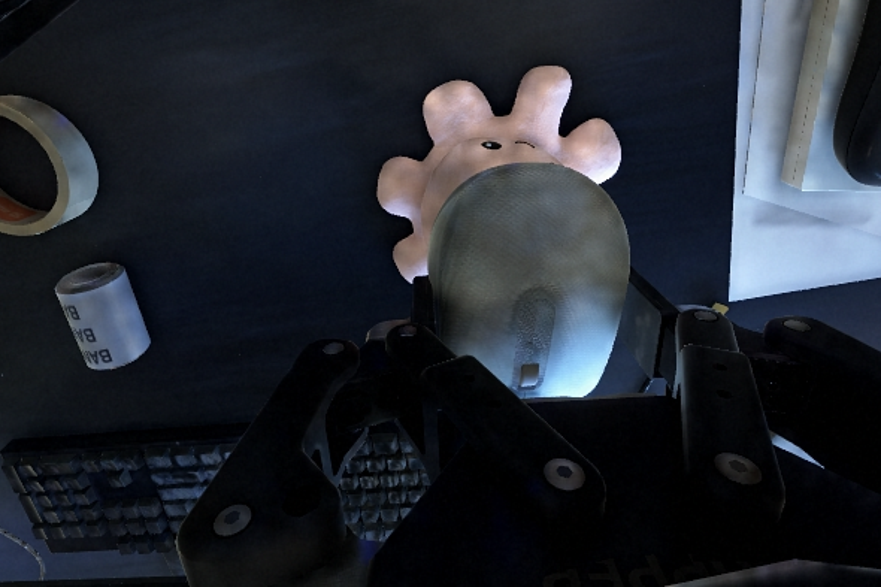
The span of the bandage roll at (99,315) along its longest direction is 0.083 m.
